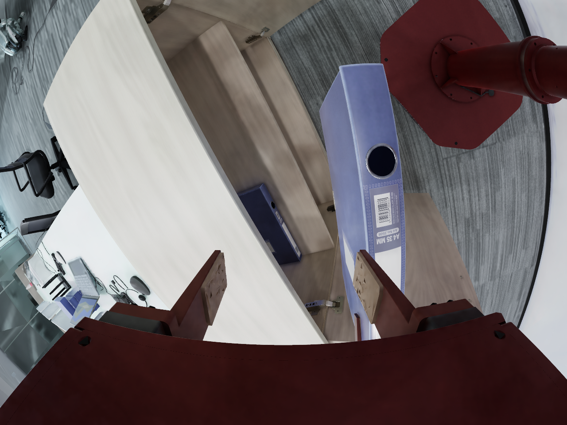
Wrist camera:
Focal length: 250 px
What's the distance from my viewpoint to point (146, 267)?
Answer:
54.8 cm
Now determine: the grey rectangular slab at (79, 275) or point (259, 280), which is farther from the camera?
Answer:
the grey rectangular slab at (79, 275)
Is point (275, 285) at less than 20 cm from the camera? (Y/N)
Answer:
N
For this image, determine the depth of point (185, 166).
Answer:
36.2 cm
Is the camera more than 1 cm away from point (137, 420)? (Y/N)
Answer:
Y
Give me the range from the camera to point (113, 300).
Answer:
116.4 cm
